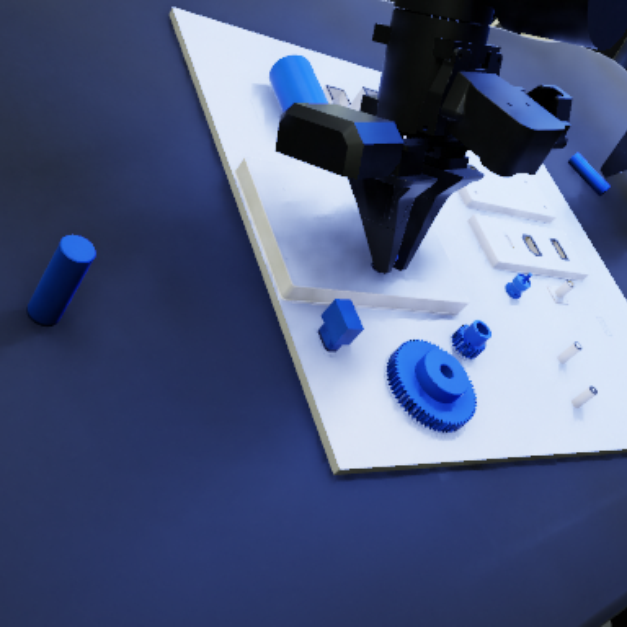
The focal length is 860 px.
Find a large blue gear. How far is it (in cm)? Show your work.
Pixel: (413, 384)
Edges: (395, 350), (467, 422)
Span in pixels = √((467 - 395)² + (422 - 350)²) = 102 px
Physical span ≈ 6.2 cm
Distance = focal length × physical span / span in pixels = 860 × 6.2 / 102 = 52.3 cm
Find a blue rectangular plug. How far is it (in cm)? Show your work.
Pixel: (343, 322)
Edges: (329, 305), (346, 344)
Span in pixels = √((346 - 329)² + (344 - 305)²) = 43 px
Physical span ≈ 2.4 cm
Distance = focal length × physical span / span in pixels = 860 × 2.4 / 43 = 48.0 cm
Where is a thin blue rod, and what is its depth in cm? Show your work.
Pixel: (575, 162)
Edges: (571, 157), (605, 191)
Span in pixels = √((605 - 571)² + (191 - 157)²) = 48 px
Physical span ≈ 5.0 cm
Distance = focal length × physical span / span in pixels = 860 × 5.0 / 48 = 89.6 cm
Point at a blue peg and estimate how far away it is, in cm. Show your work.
Pixel: (67, 255)
Edges: (44, 272), (76, 289)
Span in pixels = √((76 - 44)² + (289 - 272)²) = 36 px
Physical span ≈ 1.6 cm
Distance = focal length × physical span / span in pixels = 860 × 1.6 / 36 = 38.2 cm
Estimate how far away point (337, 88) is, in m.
0.673
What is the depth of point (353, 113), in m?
0.462
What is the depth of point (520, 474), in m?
0.541
